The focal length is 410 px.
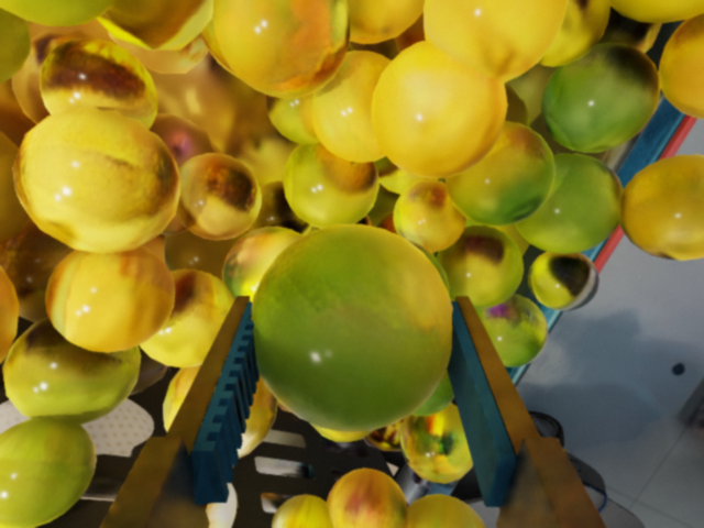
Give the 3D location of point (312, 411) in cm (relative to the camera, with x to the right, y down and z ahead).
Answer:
(-0.9, 3.5, 9.9)

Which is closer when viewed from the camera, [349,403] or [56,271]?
[349,403]

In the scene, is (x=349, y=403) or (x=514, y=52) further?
(x=514, y=52)

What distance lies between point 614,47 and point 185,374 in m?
0.25

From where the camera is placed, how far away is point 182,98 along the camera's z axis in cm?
22.9

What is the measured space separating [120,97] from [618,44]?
21.3 centimetres

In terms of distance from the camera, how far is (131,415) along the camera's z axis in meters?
0.22

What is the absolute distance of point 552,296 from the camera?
0.24 meters

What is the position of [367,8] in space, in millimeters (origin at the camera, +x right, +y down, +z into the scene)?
(6, -96, 156)

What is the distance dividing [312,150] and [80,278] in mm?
106

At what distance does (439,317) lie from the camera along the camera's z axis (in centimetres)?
10.1

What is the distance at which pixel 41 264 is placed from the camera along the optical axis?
6.95 inches

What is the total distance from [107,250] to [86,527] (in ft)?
0.37

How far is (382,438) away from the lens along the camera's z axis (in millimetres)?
274

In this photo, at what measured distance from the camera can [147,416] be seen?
227mm

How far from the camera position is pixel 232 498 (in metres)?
0.19
